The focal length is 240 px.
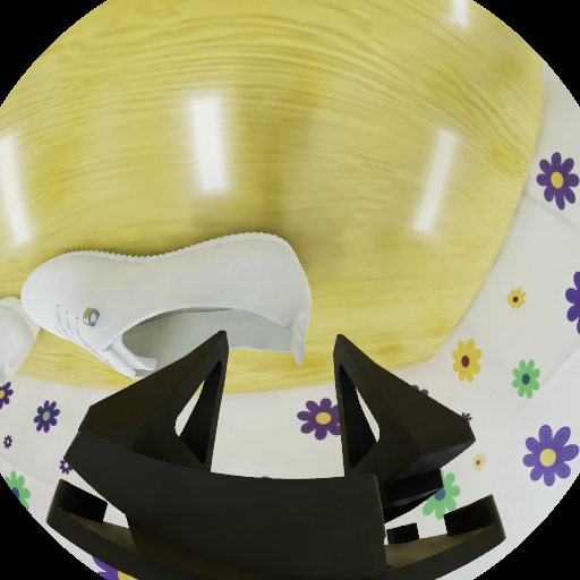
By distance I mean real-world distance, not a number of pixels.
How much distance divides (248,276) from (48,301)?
0.146 metres

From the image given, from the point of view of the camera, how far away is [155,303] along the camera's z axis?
0.103m

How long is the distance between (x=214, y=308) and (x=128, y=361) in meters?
0.088

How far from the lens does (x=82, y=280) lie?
0.109m

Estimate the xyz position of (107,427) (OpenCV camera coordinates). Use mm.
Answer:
(-42, 31, 36)

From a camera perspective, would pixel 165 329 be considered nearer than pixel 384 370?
No

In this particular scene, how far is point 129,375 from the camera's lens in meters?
0.101

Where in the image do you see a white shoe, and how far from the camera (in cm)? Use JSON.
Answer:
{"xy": [262, 307], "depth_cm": 11.1}

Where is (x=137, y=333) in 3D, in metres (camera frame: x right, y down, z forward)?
(-0.131, 0.038, 0.172)

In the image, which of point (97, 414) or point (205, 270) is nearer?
point (97, 414)

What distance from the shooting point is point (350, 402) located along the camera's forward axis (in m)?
0.093

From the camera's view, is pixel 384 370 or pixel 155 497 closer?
pixel 155 497

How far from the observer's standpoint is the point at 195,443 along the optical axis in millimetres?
79

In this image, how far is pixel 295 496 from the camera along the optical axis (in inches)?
1.23

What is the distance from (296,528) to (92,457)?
4.5 cm

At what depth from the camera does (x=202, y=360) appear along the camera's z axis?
7.8 cm

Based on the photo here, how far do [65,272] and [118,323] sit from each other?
8.0 centimetres

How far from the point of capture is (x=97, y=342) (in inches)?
3.31
